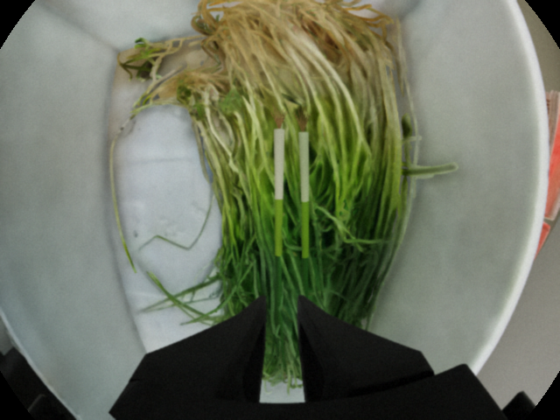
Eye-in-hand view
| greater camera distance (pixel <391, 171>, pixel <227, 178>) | pixel <227, 178> |
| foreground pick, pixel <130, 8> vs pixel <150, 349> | pixel <130, 8> |
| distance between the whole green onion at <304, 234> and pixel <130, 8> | 0.307m |
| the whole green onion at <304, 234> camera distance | 0.193m |
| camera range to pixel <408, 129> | 0.165m |
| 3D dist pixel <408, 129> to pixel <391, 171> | 0.041m |
